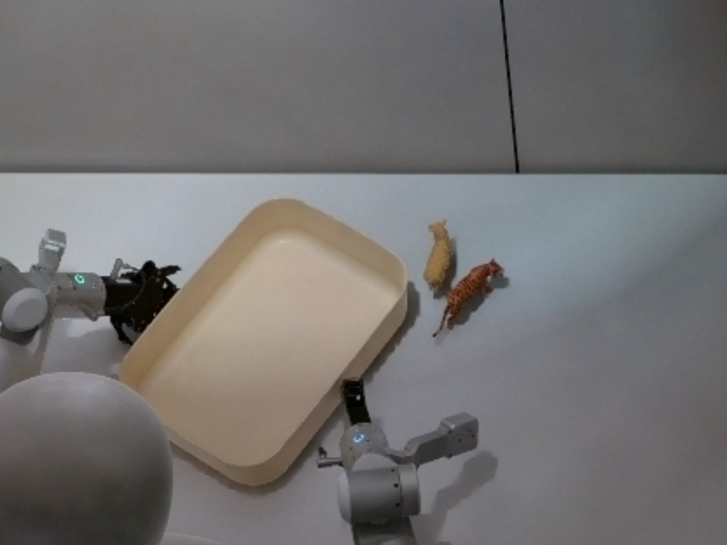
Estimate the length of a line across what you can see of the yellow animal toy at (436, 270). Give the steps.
Real span: about 10.3 cm
Edges: (433, 298), (442, 220)
Span in the image = sqrt((442 - 433)^2 + (298 - 220)^2) = 79 px
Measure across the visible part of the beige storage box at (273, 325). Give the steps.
Real span: about 36.5 cm
Edges: (178, 446), (352, 227)
Span in the image = sqrt((352 - 178)^2 + (446 - 227)^2) = 280 px
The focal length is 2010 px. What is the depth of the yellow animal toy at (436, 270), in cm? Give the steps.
Distance = focal length * real span / span in the image = 2010 * 10.3 / 79 = 262.1 cm
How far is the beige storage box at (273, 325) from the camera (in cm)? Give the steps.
Distance = focal length * real span / span in the image = 2010 * 36.5 / 280 = 262.0 cm
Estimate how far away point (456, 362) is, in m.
2.570
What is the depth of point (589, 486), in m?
2.468
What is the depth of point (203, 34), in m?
2.519
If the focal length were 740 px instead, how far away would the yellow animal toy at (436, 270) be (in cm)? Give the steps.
Distance = focal length * real span / span in the image = 740 * 10.3 / 79 = 96.5 cm
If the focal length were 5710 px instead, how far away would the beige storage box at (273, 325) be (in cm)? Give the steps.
Distance = focal length * real span / span in the image = 5710 * 36.5 / 280 = 744.3 cm
